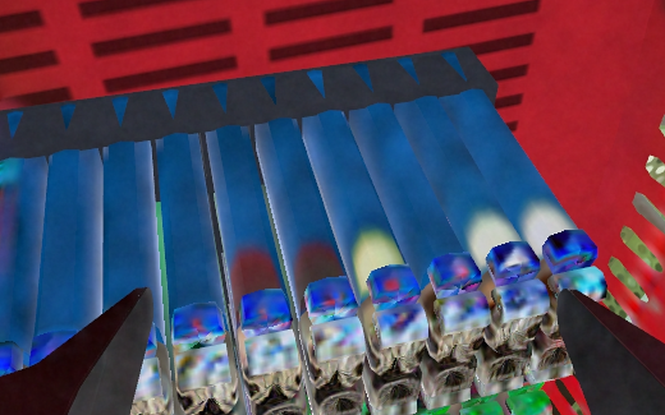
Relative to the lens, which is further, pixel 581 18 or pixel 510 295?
pixel 581 18

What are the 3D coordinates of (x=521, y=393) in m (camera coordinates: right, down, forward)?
(0.048, 0.048, 0.178)

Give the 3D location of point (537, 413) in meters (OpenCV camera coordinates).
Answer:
(0.051, 0.052, 0.175)

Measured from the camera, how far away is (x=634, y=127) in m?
0.231

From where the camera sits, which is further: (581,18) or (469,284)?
(581,18)

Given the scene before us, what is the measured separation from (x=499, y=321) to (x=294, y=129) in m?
0.065

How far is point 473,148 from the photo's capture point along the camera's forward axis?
0.171 m

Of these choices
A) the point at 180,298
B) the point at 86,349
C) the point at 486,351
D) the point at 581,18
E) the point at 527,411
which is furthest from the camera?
the point at 581,18

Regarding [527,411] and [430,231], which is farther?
[527,411]

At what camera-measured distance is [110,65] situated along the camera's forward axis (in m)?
0.169

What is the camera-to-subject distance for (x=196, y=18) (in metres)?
0.166

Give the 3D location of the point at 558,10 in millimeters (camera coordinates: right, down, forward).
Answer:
(62, -55, 194)

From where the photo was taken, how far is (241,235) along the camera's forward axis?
142 millimetres

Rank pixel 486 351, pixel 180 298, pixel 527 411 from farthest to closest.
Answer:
pixel 527 411 → pixel 486 351 → pixel 180 298

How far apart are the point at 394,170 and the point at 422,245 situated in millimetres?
22

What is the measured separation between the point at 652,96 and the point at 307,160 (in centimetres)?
12.3

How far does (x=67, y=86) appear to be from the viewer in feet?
0.555

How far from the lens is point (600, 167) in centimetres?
24.6

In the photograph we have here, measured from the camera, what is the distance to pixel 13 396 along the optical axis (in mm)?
76

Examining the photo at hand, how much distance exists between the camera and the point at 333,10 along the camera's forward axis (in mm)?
175

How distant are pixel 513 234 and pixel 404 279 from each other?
2.7 cm

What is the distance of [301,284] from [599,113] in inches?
5.33

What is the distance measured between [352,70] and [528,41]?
0.176ft
